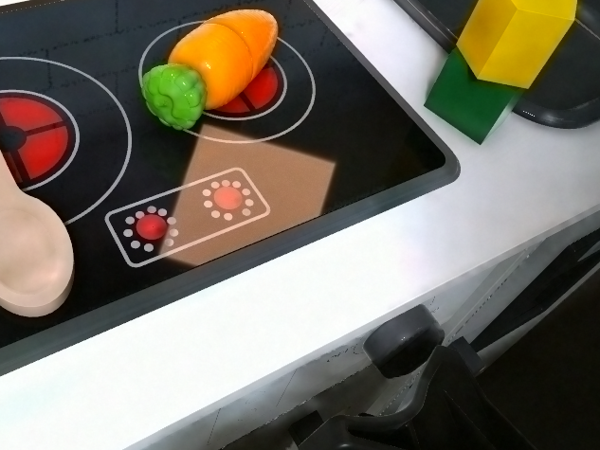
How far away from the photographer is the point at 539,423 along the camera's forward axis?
884mm

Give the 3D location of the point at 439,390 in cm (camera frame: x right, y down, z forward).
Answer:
(5.5, 6.6, 27.0)

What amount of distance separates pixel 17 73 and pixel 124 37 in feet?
0.193

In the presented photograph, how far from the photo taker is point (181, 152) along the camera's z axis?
0.288 metres

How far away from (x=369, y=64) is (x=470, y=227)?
0.108m

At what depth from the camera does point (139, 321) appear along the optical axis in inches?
9.54

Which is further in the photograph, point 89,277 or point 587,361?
point 587,361

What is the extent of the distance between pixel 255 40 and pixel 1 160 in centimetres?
12.6

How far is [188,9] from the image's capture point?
346 mm

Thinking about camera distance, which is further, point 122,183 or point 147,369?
point 122,183

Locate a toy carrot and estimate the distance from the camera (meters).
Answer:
(245, 24), 0.295 meters

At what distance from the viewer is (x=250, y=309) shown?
0.256 meters

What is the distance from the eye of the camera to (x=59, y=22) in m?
0.319

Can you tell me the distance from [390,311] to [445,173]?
3.24 inches

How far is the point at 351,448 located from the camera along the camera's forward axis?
0.193m

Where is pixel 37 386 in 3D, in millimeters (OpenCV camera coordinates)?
(-91, 56, 220)

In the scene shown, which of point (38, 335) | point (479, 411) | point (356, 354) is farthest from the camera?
point (356, 354)

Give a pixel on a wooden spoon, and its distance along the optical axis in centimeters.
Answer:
(24,265), 23.3 centimeters

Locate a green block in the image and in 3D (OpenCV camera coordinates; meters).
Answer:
(466, 101), at (0.083, -0.062, 0.328)

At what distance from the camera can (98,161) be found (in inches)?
10.81

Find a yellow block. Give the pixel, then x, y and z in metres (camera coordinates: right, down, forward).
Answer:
(502, 23), at (0.088, -0.089, 0.285)
